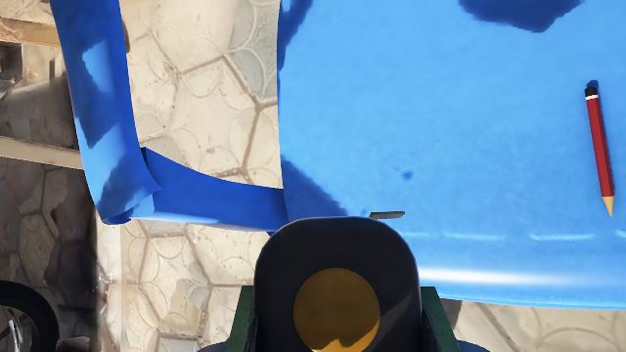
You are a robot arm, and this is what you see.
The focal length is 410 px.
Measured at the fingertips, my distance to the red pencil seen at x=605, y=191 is 231 millimetres.
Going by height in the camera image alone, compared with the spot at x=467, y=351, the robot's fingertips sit higher.
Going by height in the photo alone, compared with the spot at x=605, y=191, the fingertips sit lower.
